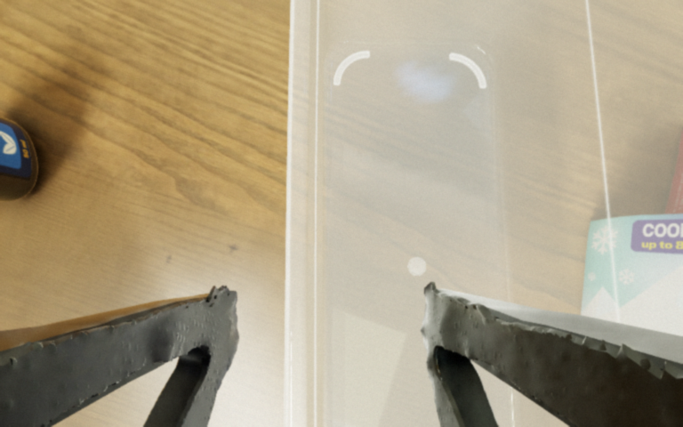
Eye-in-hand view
Compute the depth of the spot at <229, 417> in camera coordinates.
A) 164 mm B) 296 mm
Answer:
A
Hey, which is nearer the camera, the spot at <536, 343> or the spot at <249, 404>?
A) the spot at <249, 404> B) the spot at <536, 343>
Answer:
B
What is the depth value of the spot at <20, 122>?
A) 175 mm B) 1516 mm C) 359 mm D) 738 mm
Answer:
A
Can you tell how far the spot at <76, 119> is from the camera?
A) 384 mm B) 177 mm C) 81 mm
Answer:
B
So how far is the spot at <164, 27> from the spot at <249, 404>?
A) 383 mm B) 241 mm C) 152 mm D) 96 mm
Answer:
B
How far does the spot at <164, 27> lie from the point of view of this shot?
A) 55 mm B) 340 mm C) 185 mm D) 101 mm
Answer:
C
